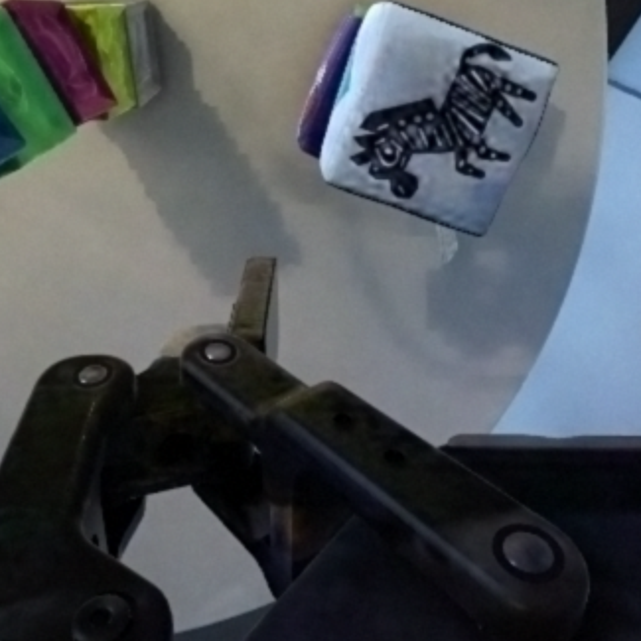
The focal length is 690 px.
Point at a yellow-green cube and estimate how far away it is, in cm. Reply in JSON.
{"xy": [105, 50], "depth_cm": 34.5}
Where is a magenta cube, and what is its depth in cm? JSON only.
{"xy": [64, 40], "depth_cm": 30.5}
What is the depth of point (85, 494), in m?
0.083
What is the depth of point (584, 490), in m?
0.086
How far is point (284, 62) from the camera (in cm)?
43.2
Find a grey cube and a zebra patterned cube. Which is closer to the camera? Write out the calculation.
Grey cube: pixel (142, 93), depth ≈ 40.3 cm
Zebra patterned cube: pixel (407, 81), depth ≈ 27.6 cm
Depths: 27.6 < 40.3
Closer: zebra patterned cube
